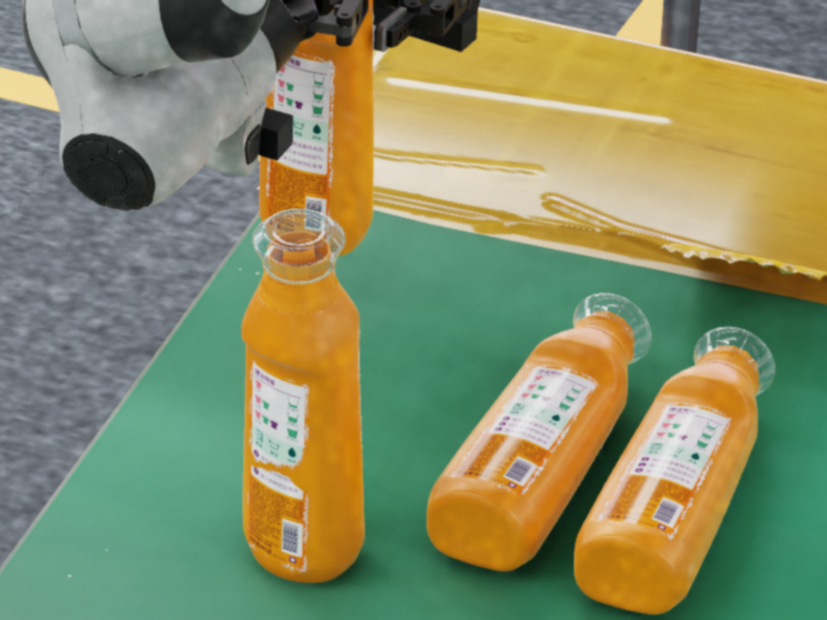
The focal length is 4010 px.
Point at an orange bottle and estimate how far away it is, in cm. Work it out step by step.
Pixel: (554, 431)
Edges: (488, 411), (585, 473)
Span in pixels = √((585 − 488)² + (473 − 411)²) = 115 px
True span ≈ 8.5 cm
Distance from the camera = focal length × true span ÷ span in pixels = 4010 × 8.5 ÷ 115 = 296.4 cm
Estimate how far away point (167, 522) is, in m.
2.94
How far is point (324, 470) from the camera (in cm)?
281.6
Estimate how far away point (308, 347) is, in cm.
275.2
